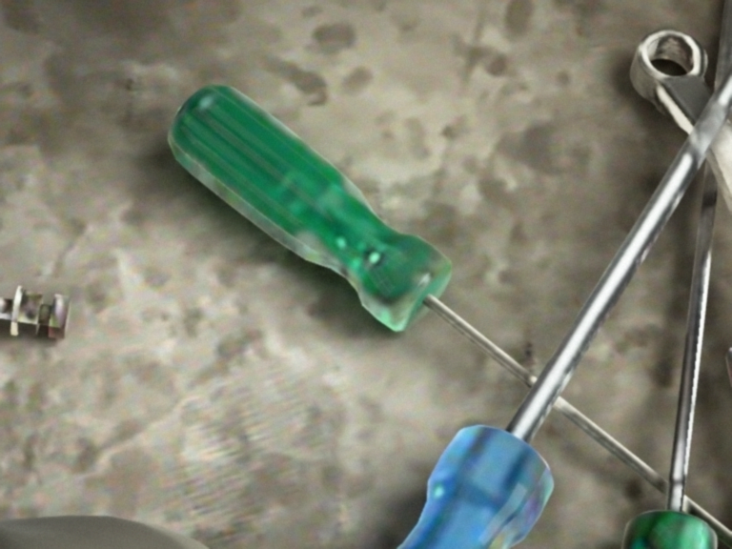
**Question:** Is the green handled screwdriver at (659, 526) less than 200 mm away from where the picture was taken? (Y/N)
**Answer:** N

**Question:** distance camera the silver bolt at (27, 304)
(in mm) Number only.
**Answer:** 562

**Question:** Give the depth of the silver ring spanner at (667, 92) relative to the camera. (in mm) Number only.
**Answer:** 625

**Question:** How far away does pixel (500, 532) sit from the point where this was shot in mm? Number only.
**Answer:** 522

